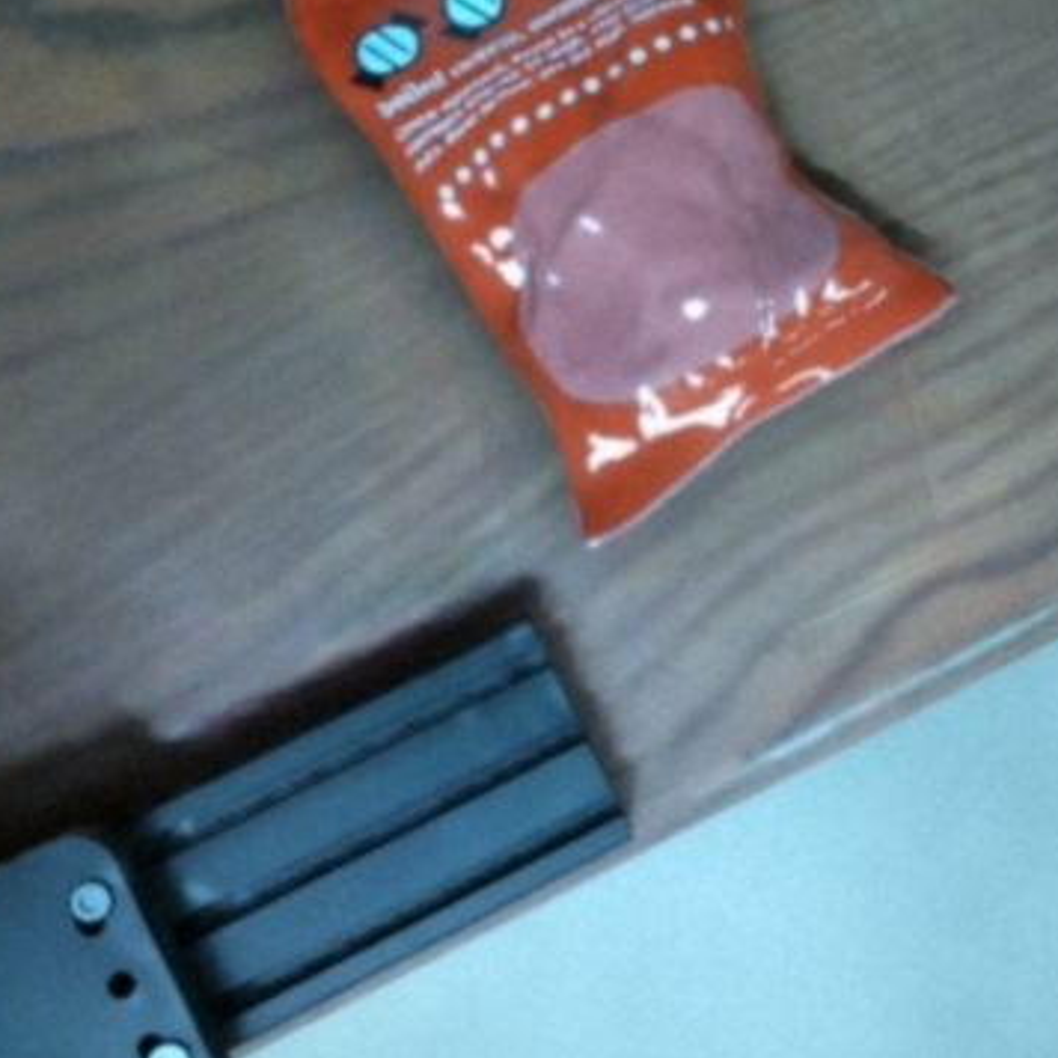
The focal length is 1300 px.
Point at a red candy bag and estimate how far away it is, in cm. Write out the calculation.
Pixel: (515, 13)
Edges: (440, 245), (754, 65)
Size in pixels = √((754 - 440)² + (245 - 65)²) = 362 px
True size ≈ 8.9 cm
Depth = focal length × true size / size in pixels = 1300 × 8.9 / 362 = 32.0 cm
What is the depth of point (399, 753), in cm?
30.9
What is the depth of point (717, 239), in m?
0.304
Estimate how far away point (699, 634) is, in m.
0.338
